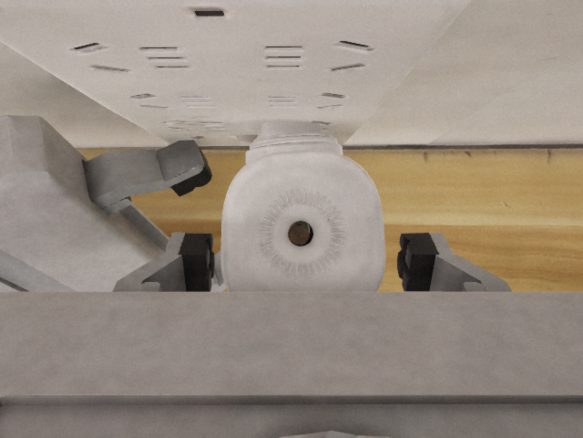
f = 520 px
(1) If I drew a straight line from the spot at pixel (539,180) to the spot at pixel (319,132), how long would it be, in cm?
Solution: Roughly 31.1 centimetres.
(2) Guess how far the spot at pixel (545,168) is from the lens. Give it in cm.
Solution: 42.7 centimetres or so.
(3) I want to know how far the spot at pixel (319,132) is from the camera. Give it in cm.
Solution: Maybe 18.3 centimetres.
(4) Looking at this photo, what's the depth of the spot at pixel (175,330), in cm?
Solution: The depth is 12.9 centimetres.
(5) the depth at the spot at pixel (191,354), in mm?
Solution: It's about 122 millimetres away.
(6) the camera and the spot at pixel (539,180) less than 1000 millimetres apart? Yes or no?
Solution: Yes
